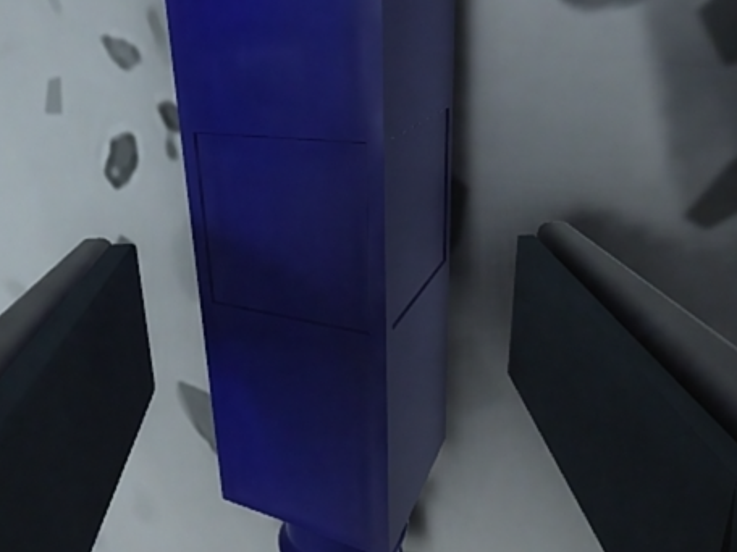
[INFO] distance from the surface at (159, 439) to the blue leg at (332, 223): 10.4 cm
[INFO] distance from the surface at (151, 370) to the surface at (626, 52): 7.7 cm
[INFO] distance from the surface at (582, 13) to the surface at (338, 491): 7.7 cm
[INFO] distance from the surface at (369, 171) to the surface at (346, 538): 5.8 cm
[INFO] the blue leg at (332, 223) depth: 7.9 cm
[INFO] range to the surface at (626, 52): 8.5 cm
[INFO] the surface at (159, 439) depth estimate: 15.7 cm
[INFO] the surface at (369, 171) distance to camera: 7.3 cm
